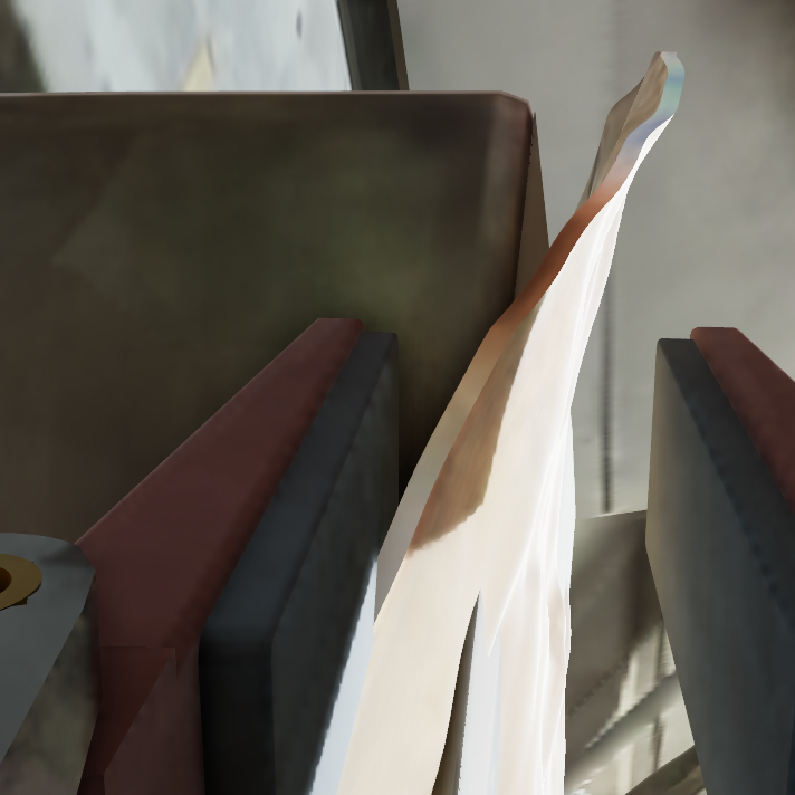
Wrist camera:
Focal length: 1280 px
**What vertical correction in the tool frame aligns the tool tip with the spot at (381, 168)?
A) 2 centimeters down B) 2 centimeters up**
B)

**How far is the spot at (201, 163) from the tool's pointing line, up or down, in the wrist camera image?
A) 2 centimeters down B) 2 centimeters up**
B)

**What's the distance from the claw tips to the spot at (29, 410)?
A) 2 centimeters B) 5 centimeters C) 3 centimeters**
B)

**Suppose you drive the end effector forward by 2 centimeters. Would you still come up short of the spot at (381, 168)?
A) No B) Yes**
B)

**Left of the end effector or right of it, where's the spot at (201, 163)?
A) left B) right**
A)

